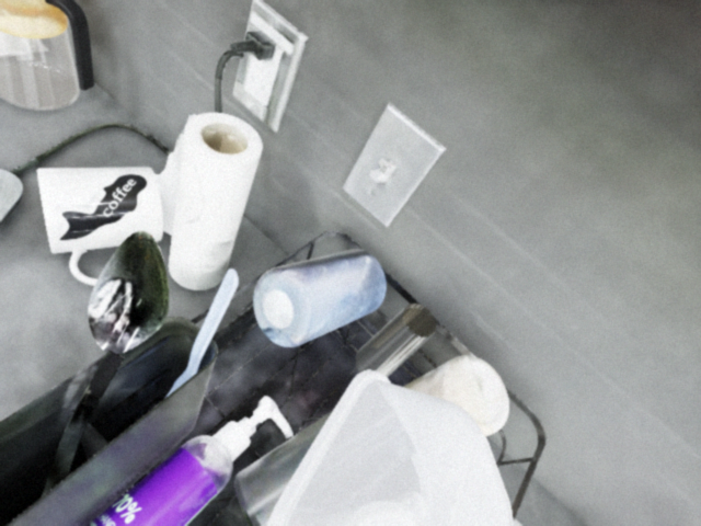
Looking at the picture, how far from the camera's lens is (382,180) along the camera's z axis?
42.8 cm

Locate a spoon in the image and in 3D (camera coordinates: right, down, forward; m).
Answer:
[113, 316], at (-0.156, 0.035, 0.287)

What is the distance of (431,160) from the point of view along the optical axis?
39.0cm

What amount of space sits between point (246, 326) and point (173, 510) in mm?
197

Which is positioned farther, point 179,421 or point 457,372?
point 457,372

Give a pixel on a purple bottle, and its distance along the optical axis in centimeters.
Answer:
(193, 483), 32.1 centimeters

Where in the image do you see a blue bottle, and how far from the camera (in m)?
(292, 307), 0.376 m

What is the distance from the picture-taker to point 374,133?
40.8cm

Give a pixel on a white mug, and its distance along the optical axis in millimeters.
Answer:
(79,206), 427 millimeters

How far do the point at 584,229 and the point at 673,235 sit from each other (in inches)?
2.27

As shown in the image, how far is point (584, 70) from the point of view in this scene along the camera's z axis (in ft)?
0.969

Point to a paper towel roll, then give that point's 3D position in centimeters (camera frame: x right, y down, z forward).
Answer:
(204,149), at (-12.1, -9.4, 36.0)

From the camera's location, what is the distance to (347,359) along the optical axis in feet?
1.699

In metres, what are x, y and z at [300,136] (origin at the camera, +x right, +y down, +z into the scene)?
(-0.054, -0.136, 0.468)

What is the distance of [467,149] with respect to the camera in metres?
0.371

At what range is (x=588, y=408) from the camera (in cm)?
44.0

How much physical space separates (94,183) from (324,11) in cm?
27.9

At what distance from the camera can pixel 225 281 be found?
0.978ft

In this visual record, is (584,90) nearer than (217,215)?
Yes

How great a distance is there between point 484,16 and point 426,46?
4.9 centimetres

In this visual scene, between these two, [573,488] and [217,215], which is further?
[573,488]

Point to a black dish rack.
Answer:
[517,402]

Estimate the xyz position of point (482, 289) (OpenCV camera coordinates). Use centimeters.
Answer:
(13.3, 2.7, 43.8)
